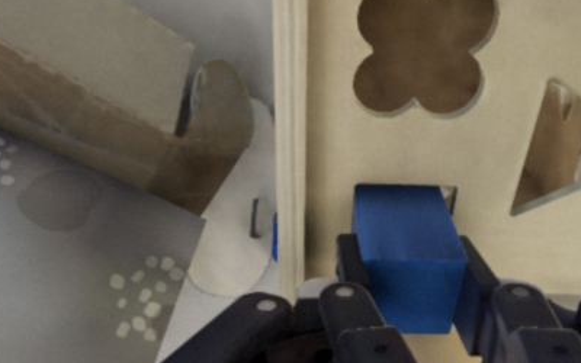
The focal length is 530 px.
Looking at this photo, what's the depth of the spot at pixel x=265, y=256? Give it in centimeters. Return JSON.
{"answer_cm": 34.9}
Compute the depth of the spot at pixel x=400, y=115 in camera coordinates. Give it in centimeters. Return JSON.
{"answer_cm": 16.3}
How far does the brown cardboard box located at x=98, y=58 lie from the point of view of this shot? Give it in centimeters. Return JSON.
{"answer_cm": 24.3}
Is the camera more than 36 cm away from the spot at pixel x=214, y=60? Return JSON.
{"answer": false}
